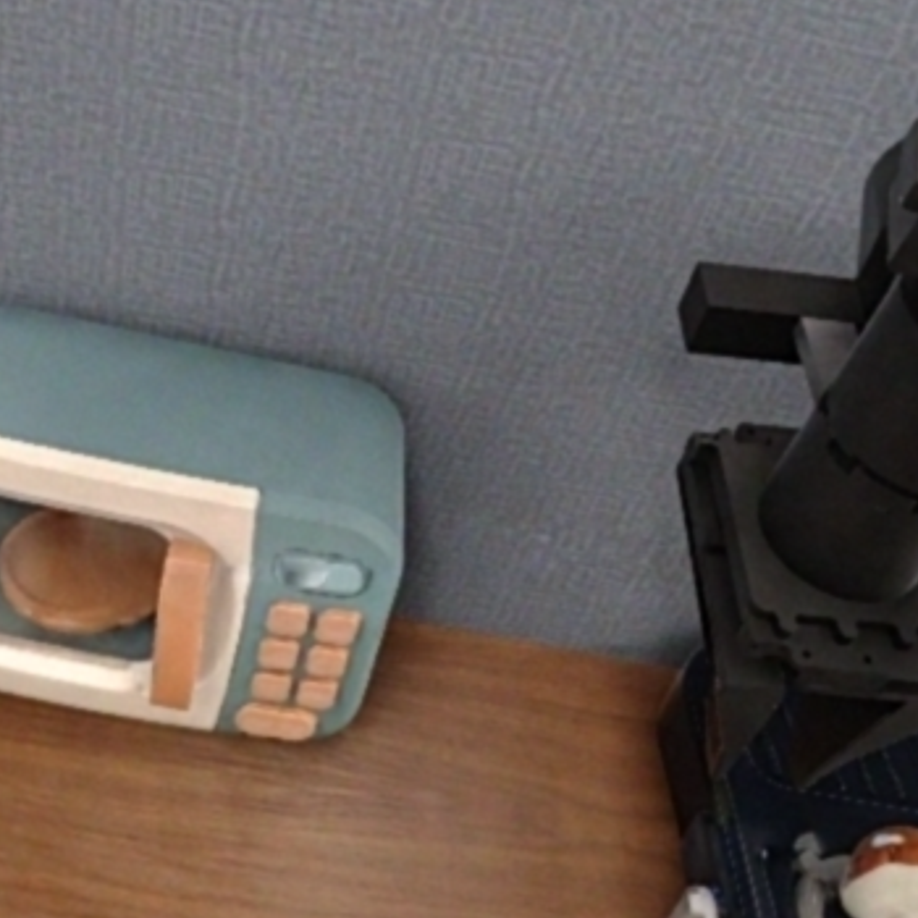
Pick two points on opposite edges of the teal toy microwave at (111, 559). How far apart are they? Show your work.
Actual size: about 17.9 cm
Edge pixels: (80, 707), (159, 336)
Size in the image = sqrt((159 - 80)^2 + (707 - 336)^2) = 379 px
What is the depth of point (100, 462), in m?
0.410
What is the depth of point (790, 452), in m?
0.335
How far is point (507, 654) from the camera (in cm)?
58.0
